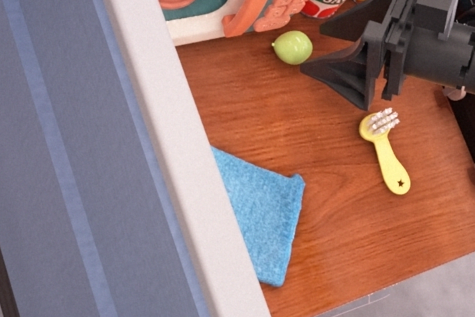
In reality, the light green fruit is thirty-five millimetres wide.
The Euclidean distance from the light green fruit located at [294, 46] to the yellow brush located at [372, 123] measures one hundred seventeen millimetres.
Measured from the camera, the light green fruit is six hundred eighty-four millimetres away.
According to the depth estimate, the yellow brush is seven hundred nineteen millimetres from the camera.
